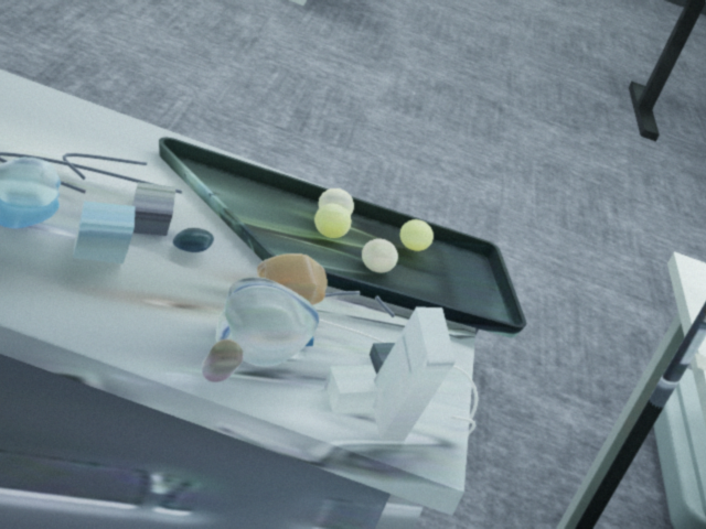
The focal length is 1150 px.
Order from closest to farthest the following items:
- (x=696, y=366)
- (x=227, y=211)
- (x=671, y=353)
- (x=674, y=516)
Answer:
(x=227, y=211), (x=696, y=366), (x=671, y=353), (x=674, y=516)

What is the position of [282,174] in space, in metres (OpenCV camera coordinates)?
(-0.102, -0.131, 1.673)

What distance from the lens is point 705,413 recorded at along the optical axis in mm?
1530

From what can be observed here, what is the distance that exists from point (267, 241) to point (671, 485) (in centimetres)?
144.3

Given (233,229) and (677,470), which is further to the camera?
(677,470)

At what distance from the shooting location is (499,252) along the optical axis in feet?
5.53

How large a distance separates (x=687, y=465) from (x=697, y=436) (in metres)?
0.11

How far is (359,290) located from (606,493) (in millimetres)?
491

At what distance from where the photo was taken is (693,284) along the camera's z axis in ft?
6.00

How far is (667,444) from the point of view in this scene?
269.7 cm

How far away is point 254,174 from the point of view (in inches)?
65.68

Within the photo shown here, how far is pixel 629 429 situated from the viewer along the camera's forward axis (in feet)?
6.47

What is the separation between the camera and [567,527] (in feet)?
6.84

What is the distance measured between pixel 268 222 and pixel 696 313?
0.67 meters

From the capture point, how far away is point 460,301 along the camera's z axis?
5.128 feet

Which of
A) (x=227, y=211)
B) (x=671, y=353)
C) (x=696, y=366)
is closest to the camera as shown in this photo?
(x=227, y=211)

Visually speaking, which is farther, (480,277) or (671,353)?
(671,353)

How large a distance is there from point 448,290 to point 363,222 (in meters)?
0.18

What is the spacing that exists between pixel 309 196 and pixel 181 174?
7.62 inches

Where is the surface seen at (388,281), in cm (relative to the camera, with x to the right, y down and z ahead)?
(4.8, 2.3, 154.5)

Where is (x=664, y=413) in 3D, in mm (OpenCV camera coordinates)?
(752, 361, 2790)

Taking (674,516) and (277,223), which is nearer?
(277,223)

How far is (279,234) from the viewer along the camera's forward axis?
155.8 centimetres
